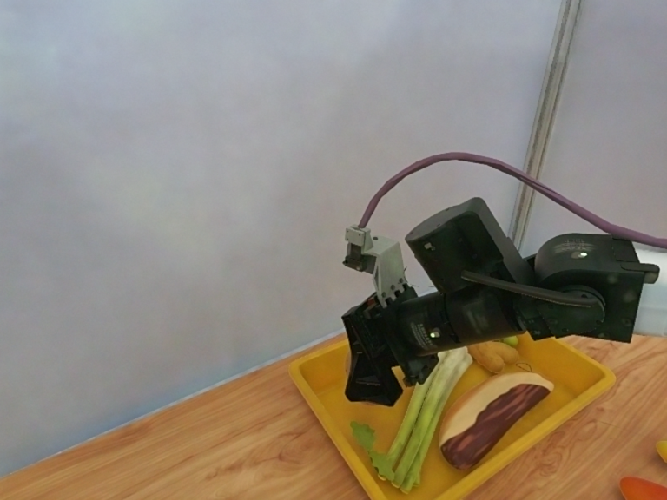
[request] Compute the depth of the spot at (520, 154) in camera coordinates. No need to be exact.
[reply] 0.85 m.
[request] how far away is the spot at (366, 359) from the camera in this shot
No need to be exact.
[reply] 0.41 m.
[request] What is the direct line distance between the spot at (366, 359) and the spot at (424, 184)? No need to be exact.
[reply] 0.41 m.
[request] What's the camera depth reading for the spot at (424, 184)? No need to be exact.
[reply] 0.71 m.
